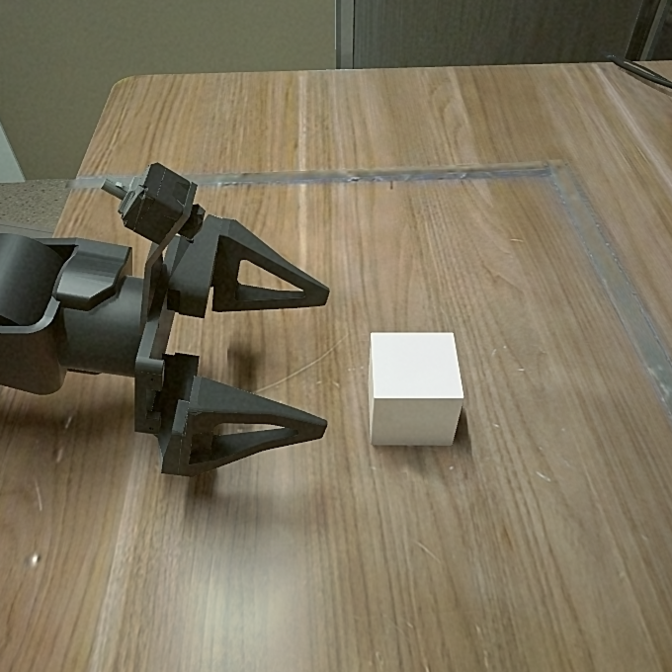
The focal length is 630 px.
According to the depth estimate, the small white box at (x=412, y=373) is 14.7 inches from the camera.
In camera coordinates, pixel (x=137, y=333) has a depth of 13.0 inches.
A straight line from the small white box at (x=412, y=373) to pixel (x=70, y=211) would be 14.5 inches long.
